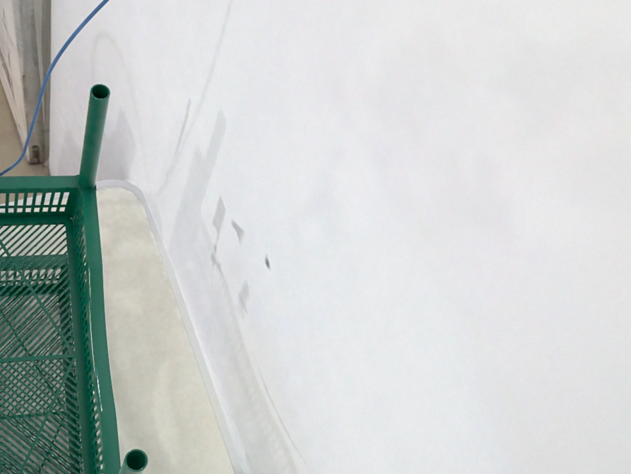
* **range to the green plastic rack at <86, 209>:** 120 cm
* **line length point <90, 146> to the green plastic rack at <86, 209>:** 10 cm
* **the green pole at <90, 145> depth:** 113 cm
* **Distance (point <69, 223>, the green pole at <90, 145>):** 16 cm
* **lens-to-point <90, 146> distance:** 113 cm
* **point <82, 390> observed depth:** 116 cm
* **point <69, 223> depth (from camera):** 125 cm
